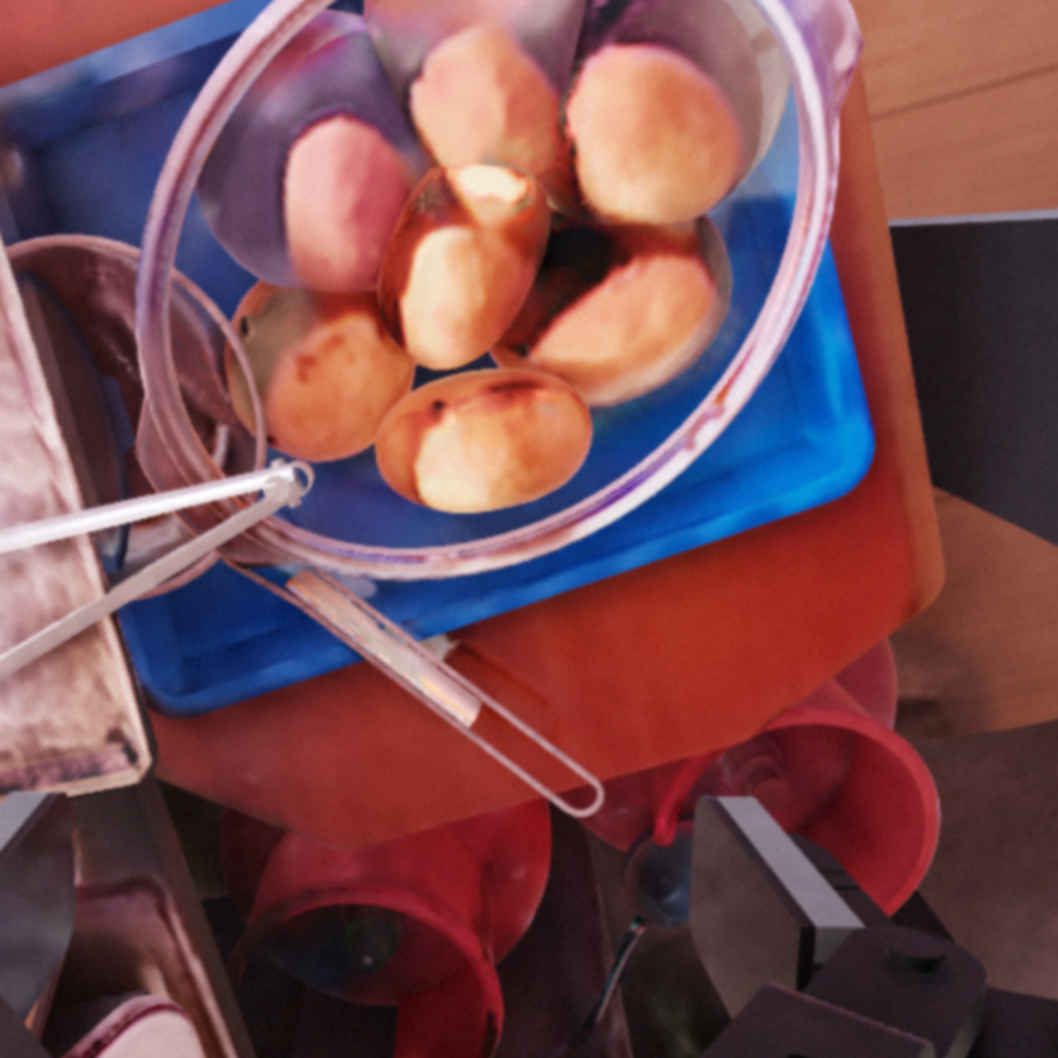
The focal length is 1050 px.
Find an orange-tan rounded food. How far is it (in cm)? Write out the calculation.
Pixel: (349, 378)
Opposite edges: (307, 291), (357, 453)
Apparent span = √((357 - 307)² + (453 - 291)²) = 170 px
Actual span ≈ 7.3 cm
Distance = focal length · actual span / apparent span = 1050 · 7.3 / 170 = 45.1 cm
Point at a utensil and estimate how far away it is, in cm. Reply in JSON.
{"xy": [410, 669], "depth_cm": 48.8}
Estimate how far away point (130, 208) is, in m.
0.481
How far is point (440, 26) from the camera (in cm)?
38.6
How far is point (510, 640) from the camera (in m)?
0.533
